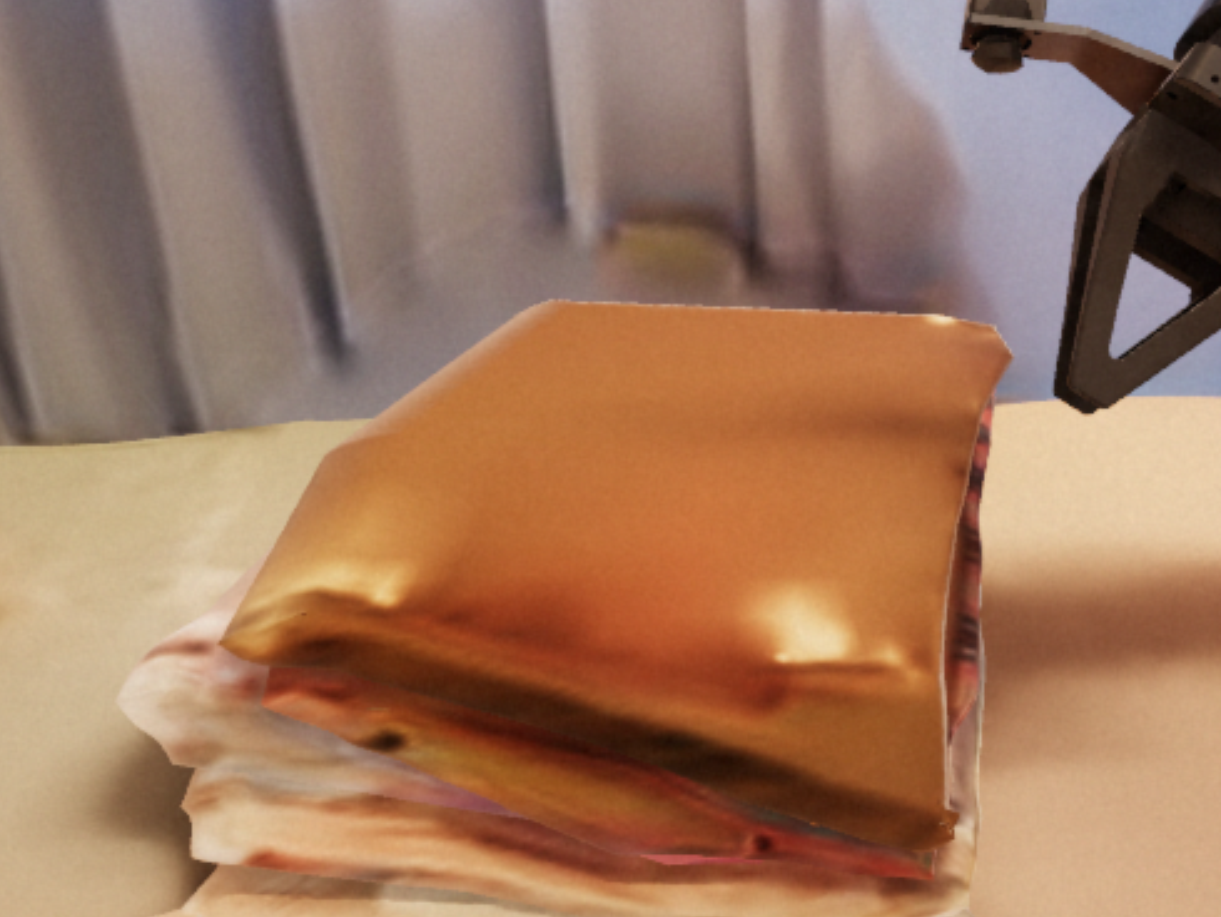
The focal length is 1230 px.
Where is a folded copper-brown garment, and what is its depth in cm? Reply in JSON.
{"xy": [711, 589], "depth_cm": 41.2}
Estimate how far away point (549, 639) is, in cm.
38.8
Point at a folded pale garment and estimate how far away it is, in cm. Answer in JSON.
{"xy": [305, 821], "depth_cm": 39.2}
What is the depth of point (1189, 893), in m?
0.413
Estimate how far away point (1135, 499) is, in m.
0.657
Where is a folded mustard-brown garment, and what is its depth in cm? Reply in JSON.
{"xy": [504, 758], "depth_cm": 38.1}
